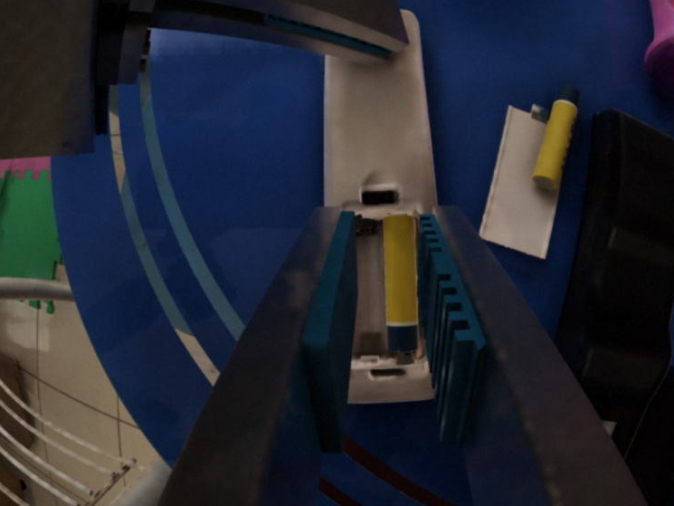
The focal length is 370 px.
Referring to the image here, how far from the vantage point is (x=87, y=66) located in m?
0.073

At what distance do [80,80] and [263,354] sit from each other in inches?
3.73

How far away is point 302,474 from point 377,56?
0.122 meters

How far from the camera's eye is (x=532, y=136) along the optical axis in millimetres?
122

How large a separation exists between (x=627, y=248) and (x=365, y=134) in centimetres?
10.0

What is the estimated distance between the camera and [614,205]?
3.87 inches

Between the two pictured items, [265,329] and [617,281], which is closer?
[265,329]

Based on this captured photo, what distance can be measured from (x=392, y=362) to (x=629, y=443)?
100mm

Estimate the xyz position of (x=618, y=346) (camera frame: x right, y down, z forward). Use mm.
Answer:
(91, 32, 92)

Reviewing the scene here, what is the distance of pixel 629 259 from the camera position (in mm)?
99

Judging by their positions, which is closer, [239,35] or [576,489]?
[576,489]

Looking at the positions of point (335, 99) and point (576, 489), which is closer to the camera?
point (576, 489)

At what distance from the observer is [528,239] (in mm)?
119

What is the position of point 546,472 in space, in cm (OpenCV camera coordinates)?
(1.5, 1.6, 2.0)

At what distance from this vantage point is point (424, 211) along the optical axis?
0.368ft

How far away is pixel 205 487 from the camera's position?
0.022m

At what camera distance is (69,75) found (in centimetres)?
7.3
